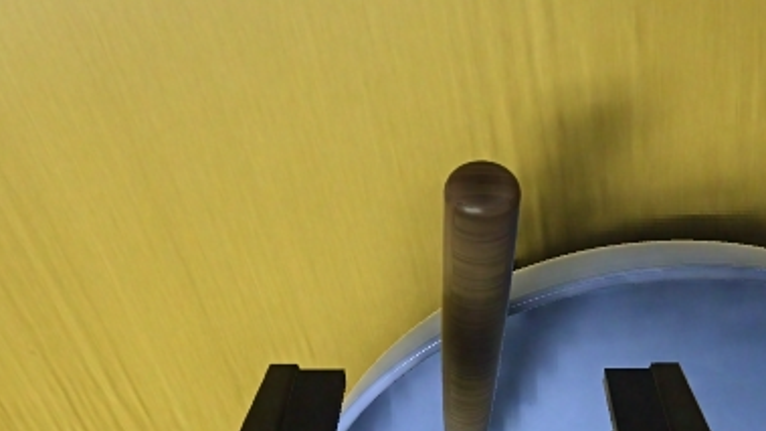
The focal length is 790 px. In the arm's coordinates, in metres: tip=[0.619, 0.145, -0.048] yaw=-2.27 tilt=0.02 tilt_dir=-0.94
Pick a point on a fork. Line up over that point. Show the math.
Fork: pixel (482, 225)
Going straight down, the gripper lands at: (473, 317)
Gap right in the picture ≈ 0.002 m
Gap up in the picture ≈ 0.025 m
Picture right, in the arm's axes = (cos(yaw), sin(yaw)) = (cos(-2.27), sin(-2.27)) = (-0.644, -0.765)
Picture up, in the arm's axes = (-sin(yaw), cos(yaw)) = (0.765, -0.644)
Move = gap right * picture right + gap up * picture up = 0.002 * (-0.644, -0.765) + 0.025 * (0.765, -0.644) = (0.018, -0.018) m
New position = tip + move = (0.619, 0.145) + (0.018, -0.018) = (0.637, 0.127) m
Distance to move = sqrt(0.018^2 + (-0.018)^2) = 0.025 m
Lined up before the move (within 0.02 m)? 0.025 >= 0.02, so no
